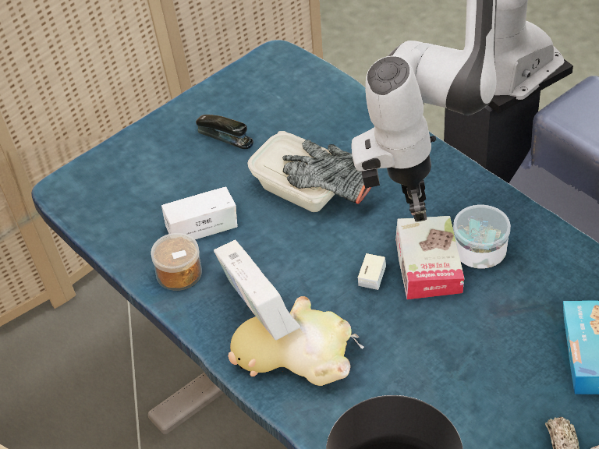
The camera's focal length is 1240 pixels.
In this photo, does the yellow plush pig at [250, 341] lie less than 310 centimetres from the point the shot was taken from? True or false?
True.
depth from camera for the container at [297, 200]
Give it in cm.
Approximately 235 centimetres.
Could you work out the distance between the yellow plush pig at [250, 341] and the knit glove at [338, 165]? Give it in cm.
About 43 centimetres, straight-line.
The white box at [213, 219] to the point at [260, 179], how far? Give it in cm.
My estimate is 13 centimetres.
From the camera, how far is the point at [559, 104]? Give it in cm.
Roughly 248 centimetres.
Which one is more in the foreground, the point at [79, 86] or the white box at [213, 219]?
The white box at [213, 219] is in front.
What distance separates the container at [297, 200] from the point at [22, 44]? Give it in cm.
Around 76 centimetres, point to point.
